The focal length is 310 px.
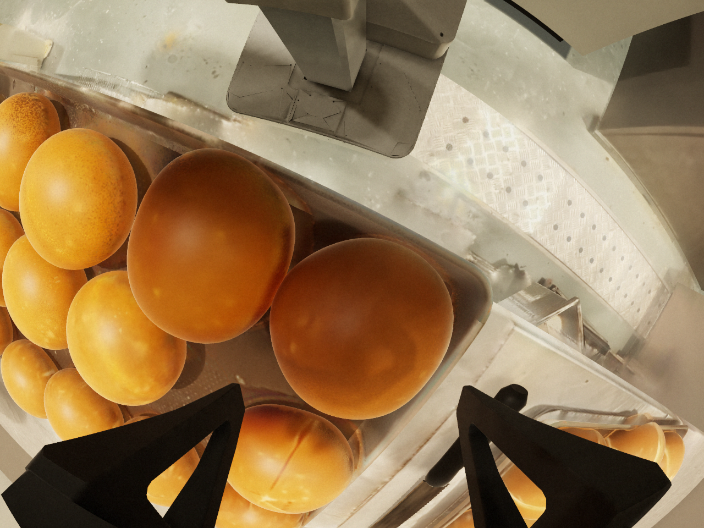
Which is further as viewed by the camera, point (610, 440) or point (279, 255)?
point (610, 440)

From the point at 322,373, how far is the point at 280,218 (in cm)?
7.1

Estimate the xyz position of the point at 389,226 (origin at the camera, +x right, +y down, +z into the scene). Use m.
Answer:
(0.018, -0.018, 0.152)

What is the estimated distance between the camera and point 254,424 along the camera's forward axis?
0.591ft

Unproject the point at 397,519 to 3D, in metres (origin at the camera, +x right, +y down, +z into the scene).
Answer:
(0.051, 0.281, 0.259)

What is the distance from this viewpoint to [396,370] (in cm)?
12.7

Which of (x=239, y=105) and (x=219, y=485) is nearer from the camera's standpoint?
(x=219, y=485)

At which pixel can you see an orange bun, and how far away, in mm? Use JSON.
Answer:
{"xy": [353, 297], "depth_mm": 126}

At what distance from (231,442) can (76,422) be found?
0.779ft

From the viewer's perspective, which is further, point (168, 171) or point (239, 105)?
point (239, 105)

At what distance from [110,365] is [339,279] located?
0.483 feet

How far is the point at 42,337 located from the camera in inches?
5.82

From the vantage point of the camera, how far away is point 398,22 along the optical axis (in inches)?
19.91

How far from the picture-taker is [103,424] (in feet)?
0.644

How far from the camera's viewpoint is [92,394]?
7.90 inches

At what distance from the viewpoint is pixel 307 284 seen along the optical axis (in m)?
0.135

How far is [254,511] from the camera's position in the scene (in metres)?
0.200

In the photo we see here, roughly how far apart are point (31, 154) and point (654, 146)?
131.2 cm
